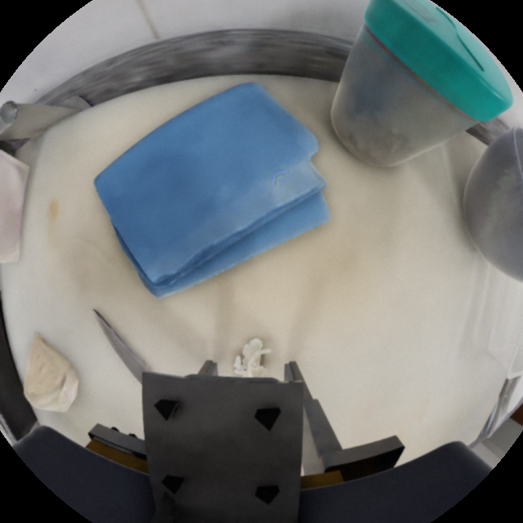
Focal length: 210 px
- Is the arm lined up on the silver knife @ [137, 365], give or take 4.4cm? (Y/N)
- N
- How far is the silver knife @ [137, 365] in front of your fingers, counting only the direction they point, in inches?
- 0.4in
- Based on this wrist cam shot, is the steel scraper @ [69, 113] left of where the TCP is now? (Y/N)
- Y
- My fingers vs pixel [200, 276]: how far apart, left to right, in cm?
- 3.3cm to the left
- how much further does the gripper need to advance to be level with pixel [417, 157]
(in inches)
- 0.6in
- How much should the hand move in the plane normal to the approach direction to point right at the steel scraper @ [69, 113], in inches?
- 8.1in to the left, then 9.4in up
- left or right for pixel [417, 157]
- right
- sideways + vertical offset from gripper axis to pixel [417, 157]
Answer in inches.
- 5.7in to the right, then 6.6in up
